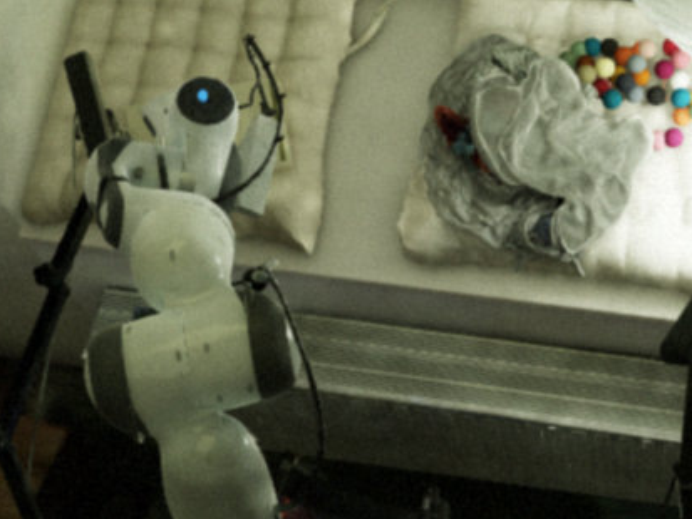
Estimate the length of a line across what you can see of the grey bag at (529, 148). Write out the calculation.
Actual span ≈ 24.9 cm
Opposite edges: (471, 230), (579, 80)
Apparent span = √((579 − 471)² + (230 − 80)²) = 185 px
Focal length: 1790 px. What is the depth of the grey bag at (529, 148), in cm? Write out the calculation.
Distance = focal length × actual span ÷ apparent span = 1790 × 24.9 ÷ 185 = 240.9 cm
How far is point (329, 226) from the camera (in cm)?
255.8
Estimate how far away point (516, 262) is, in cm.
244.1
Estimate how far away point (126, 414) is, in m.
1.79
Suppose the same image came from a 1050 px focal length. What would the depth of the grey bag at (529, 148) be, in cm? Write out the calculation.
Distance = focal length × actual span ÷ apparent span = 1050 × 24.9 ÷ 185 = 141.3 cm
